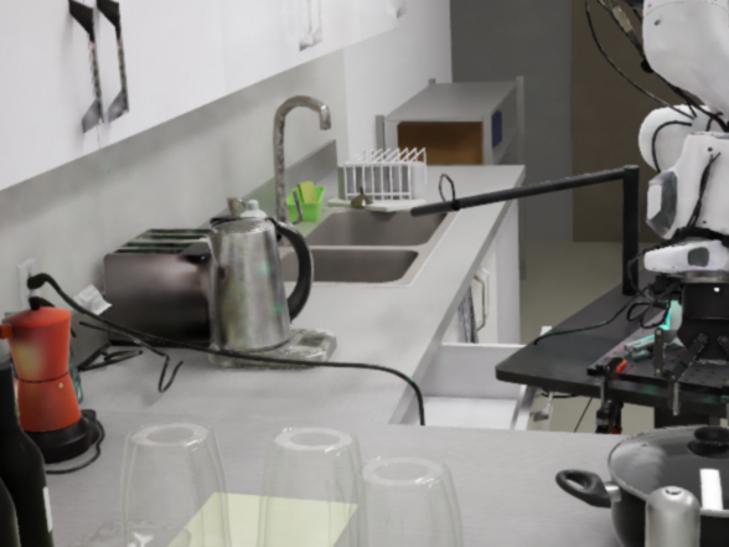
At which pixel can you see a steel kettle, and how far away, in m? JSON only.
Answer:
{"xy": [258, 273], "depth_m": 2.179}

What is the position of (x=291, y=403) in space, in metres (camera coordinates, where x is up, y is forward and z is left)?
(-0.218, 2.025, 0.121)

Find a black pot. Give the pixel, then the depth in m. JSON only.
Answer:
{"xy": [603, 495], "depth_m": 1.415}

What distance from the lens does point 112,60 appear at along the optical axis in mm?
1659

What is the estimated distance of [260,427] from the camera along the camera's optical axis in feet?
6.34

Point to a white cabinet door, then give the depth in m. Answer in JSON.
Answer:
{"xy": [267, 1], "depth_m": 2.333}

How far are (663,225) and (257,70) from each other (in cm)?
99.2

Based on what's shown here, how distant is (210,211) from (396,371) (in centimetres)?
106.5

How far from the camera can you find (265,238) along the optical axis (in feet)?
7.16

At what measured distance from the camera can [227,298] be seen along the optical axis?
2191 mm

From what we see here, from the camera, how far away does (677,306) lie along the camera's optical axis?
2034 millimetres

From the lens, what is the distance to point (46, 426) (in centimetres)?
182.3

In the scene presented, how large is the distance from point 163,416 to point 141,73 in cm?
58.0

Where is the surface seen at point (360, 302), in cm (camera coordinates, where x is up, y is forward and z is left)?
(-6.1, 257.8, 0.9)

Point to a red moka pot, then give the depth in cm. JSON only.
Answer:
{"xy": [44, 355], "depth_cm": 180.0}

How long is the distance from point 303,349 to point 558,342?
1.517 ft

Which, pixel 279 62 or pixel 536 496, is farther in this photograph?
pixel 279 62

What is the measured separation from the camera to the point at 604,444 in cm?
180.7

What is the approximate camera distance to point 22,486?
1385 millimetres

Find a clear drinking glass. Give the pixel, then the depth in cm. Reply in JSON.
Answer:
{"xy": [170, 460], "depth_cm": 130.9}

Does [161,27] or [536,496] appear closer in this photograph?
[536,496]

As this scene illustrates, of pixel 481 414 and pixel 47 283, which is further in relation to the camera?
pixel 481 414
